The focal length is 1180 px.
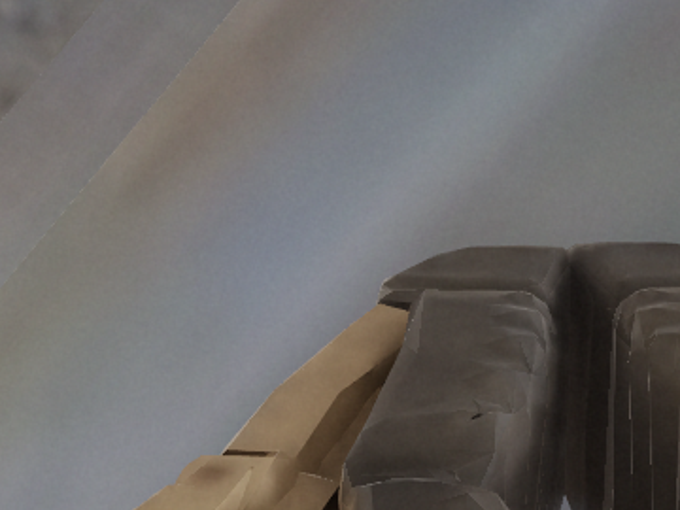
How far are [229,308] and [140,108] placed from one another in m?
0.244

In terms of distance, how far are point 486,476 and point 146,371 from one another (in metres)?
0.105

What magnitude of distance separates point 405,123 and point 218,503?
97 millimetres

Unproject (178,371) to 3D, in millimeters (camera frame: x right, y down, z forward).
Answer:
(-21, 15, 160)

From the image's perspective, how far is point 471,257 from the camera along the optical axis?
97mm

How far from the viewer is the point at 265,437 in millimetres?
73

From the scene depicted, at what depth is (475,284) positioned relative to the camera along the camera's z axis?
9.1 centimetres

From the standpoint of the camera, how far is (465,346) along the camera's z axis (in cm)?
7.6

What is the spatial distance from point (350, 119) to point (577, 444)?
0.073 metres

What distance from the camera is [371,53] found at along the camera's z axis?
0.547 feet

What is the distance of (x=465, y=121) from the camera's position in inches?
5.82

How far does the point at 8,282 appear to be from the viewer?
197 millimetres

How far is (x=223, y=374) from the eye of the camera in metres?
0.154

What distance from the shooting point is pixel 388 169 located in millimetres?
153

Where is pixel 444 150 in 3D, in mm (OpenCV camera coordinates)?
(13, -13, 148)

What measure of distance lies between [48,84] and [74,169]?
55mm

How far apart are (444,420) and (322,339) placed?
0.079 m

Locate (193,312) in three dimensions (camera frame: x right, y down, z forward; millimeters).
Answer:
(-20, 8, 164)
